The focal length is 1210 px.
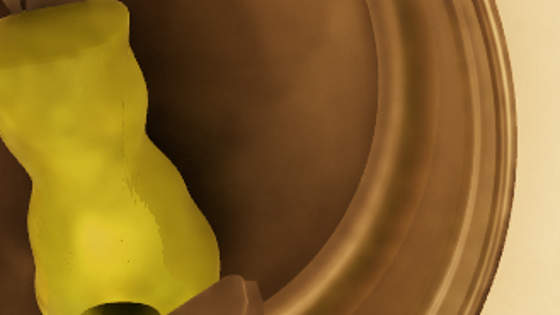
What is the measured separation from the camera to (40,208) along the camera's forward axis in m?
0.140

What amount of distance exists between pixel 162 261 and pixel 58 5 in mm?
32

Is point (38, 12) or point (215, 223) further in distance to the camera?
point (215, 223)

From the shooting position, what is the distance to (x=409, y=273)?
5.81 inches

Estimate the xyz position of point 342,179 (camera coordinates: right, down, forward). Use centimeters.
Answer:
(0.8, 0.3, 16.0)

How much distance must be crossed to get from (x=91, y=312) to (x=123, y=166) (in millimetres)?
24

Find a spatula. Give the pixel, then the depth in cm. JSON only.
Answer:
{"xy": [101, 183], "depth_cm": 13.6}

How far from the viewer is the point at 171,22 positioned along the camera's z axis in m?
0.155

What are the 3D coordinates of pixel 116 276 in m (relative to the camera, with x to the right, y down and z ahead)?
(-0.019, 0.014, 0.139)

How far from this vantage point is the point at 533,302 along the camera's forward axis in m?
0.171

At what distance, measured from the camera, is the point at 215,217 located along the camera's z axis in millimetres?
162

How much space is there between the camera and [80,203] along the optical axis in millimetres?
137

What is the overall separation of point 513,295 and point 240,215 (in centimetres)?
4.1

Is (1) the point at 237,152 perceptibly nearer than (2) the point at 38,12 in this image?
No

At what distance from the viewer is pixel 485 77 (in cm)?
12.8

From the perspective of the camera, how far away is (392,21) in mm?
154

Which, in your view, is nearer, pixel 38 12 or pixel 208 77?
pixel 38 12
